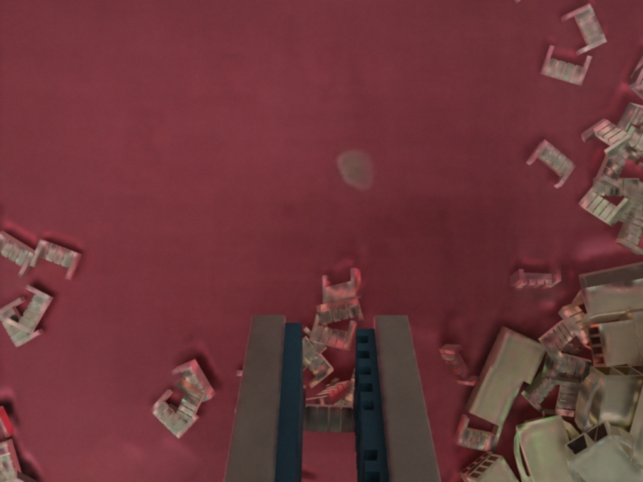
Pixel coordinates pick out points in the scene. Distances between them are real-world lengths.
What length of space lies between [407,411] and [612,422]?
107 mm

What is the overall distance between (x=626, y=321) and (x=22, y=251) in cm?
16.2

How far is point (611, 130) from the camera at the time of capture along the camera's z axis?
20.4cm

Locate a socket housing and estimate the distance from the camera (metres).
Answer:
[520,361], 0.206 metres

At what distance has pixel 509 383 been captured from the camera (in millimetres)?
206

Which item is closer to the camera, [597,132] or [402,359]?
[402,359]

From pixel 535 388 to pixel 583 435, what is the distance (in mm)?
17

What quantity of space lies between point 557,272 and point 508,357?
0.027m

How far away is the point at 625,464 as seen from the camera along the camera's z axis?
191 mm

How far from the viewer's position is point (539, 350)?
0.206 metres

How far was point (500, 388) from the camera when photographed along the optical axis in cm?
20.6

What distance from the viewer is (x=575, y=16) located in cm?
20.6

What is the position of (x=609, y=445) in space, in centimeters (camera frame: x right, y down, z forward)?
(7.2, 5.2, 19.0)

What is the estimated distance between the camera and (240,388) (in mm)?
118

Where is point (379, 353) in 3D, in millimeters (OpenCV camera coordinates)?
(10, 19, 125)

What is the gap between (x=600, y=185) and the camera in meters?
0.206

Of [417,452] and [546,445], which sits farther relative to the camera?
[546,445]
